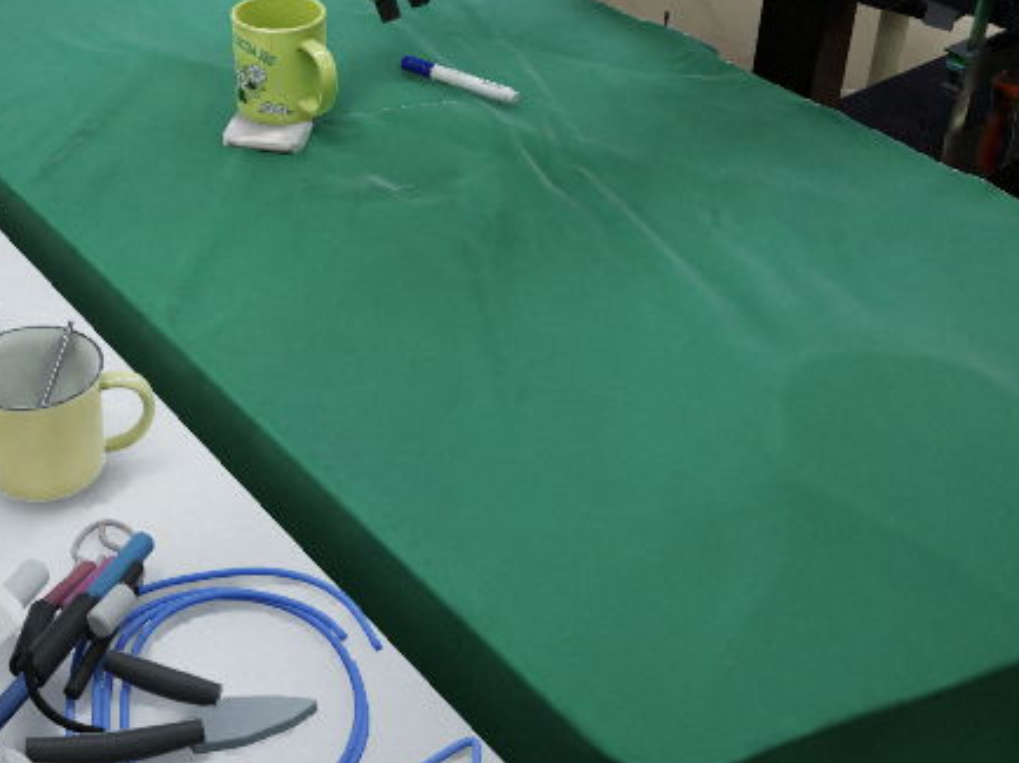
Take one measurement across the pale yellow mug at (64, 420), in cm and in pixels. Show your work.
Physical size ~ 11.8 cm
Edge pixels: (40, 324), (81, 488)
Size in the image = sqrt((81 - 40)**2 + (488 - 324)**2) = 169 px
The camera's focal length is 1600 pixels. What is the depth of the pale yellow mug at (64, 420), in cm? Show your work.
Depth = focal length * physical size / size in the image = 1600 * 11.8 / 169 = 111.7 cm
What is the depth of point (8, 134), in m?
1.48
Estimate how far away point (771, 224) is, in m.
1.32
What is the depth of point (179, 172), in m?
1.41
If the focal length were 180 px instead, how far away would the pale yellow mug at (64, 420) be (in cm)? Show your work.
Depth = focal length * physical size / size in the image = 180 * 11.8 / 169 = 12.6 cm
